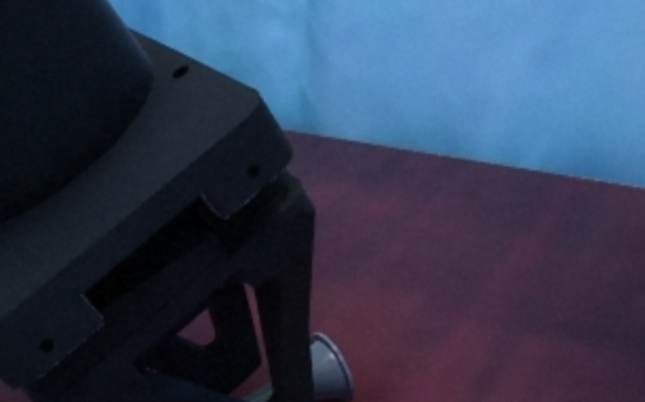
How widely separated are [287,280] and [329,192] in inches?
8.93

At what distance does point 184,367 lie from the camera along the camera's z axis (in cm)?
24.1

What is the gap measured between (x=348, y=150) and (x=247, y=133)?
12.72 inches

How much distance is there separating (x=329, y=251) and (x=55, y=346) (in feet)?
0.714

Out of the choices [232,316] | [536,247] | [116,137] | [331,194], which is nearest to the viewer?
[116,137]

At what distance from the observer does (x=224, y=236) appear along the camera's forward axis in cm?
18.0

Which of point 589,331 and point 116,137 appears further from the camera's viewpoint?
point 589,331

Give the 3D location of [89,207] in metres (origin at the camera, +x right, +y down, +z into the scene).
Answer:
(-0.040, 0.001, 0.152)

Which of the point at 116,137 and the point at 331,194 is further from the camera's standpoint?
the point at 331,194

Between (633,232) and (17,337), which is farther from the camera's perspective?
(633,232)

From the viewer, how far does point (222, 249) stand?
0.174m

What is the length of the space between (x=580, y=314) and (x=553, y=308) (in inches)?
0.40

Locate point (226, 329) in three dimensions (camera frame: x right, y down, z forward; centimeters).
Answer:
(-2.7, 3.6, 24.4)

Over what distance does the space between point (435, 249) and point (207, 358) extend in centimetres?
14.2

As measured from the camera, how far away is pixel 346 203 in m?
0.405

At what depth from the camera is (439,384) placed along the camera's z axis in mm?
269

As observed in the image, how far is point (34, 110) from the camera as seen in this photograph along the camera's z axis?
0.507 ft

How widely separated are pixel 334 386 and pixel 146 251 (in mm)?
93

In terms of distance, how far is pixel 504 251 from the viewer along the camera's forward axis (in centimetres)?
35.7

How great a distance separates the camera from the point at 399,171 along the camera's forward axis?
44.3 centimetres

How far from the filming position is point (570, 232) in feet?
1.227

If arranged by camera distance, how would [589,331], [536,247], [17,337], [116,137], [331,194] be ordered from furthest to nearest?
[331,194] → [536,247] → [589,331] → [116,137] → [17,337]

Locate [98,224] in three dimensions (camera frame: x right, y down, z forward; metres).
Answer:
(-0.037, 0.004, 0.147)
